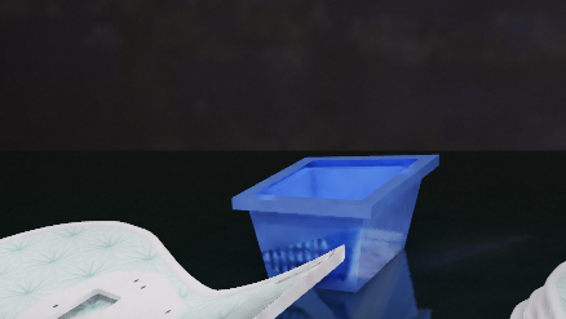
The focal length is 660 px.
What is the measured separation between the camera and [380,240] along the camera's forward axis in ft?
2.262

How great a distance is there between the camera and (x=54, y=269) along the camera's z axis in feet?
1.204

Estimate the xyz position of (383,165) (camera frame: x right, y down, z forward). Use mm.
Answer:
(106, 10, 769)

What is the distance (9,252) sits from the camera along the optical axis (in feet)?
1.291

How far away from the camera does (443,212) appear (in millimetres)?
870

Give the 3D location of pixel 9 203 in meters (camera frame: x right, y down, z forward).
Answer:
(-0.431, 0.067, 0.984)

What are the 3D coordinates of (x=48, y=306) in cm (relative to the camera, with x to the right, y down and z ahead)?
(-12.4, 7.8, 32.7)

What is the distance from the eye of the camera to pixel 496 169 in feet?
3.364

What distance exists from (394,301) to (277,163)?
1.646 feet

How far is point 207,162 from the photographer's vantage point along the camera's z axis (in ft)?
3.772

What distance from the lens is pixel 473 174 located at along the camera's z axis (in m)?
1.008

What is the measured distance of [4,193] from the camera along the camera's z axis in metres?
1.037

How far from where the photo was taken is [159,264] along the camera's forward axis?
14.30 inches
